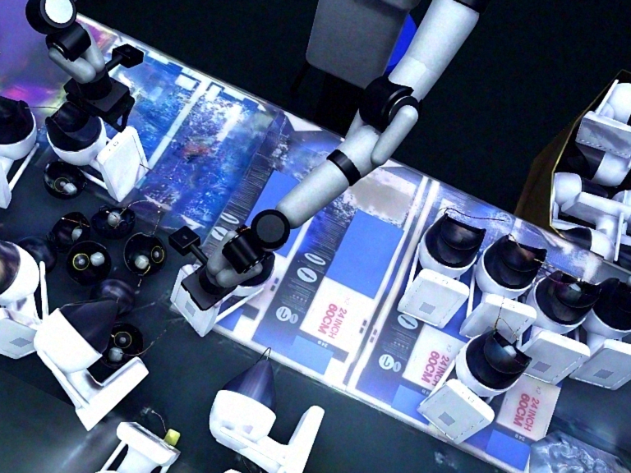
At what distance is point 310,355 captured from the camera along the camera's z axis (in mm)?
1440

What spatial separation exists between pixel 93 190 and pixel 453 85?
1.615m

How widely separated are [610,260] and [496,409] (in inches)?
22.68

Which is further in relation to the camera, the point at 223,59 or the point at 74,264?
the point at 223,59

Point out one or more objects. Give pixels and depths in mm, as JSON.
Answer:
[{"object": "white housing", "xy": [231, 419], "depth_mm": 1259}, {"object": "black dome cover", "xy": [154, 250], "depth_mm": 1458}]

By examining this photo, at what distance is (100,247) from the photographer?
4.640 ft

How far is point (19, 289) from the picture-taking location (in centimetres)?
130.0

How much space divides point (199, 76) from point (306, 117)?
3.023 ft

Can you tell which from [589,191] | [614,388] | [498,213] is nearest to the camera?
[614,388]

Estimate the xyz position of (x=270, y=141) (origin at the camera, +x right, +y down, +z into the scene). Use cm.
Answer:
(-10.1, -21.3, 162.3)

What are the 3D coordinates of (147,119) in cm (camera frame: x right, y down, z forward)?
(-37.3, -26.0, 159.6)

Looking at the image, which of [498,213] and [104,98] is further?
[498,213]

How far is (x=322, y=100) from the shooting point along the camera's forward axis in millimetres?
1847

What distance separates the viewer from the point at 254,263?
1.184 m

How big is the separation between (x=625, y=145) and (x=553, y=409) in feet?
2.670

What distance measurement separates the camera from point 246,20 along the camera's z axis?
267.9cm

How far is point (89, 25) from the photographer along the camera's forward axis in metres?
1.672

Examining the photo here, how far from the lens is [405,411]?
4.680 ft
